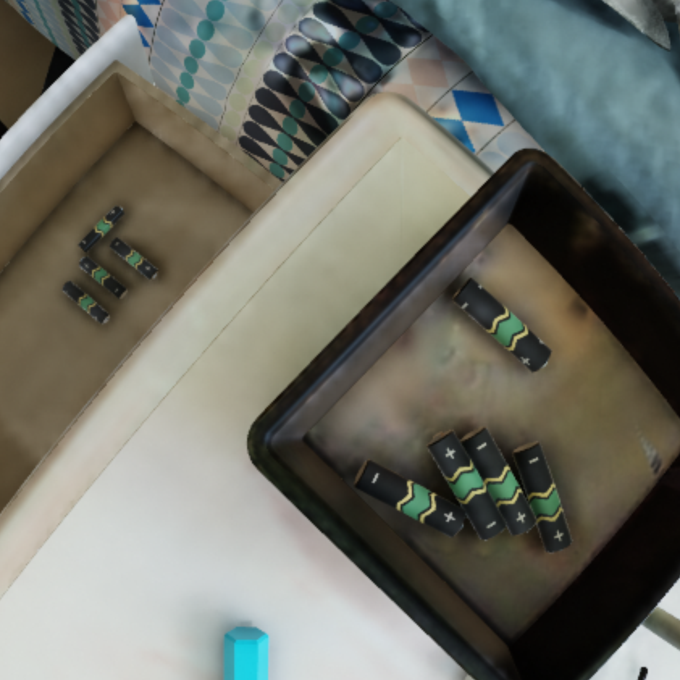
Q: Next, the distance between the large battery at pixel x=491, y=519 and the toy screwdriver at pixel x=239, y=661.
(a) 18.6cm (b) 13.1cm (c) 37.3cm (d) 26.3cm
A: (b)
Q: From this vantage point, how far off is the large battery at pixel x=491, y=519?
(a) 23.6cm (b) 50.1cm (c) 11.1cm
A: (a)
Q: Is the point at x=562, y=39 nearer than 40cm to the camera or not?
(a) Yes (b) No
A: (a)
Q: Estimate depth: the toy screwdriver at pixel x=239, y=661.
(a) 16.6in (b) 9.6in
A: (b)
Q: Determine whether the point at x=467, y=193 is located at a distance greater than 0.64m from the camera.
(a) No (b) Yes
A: (a)
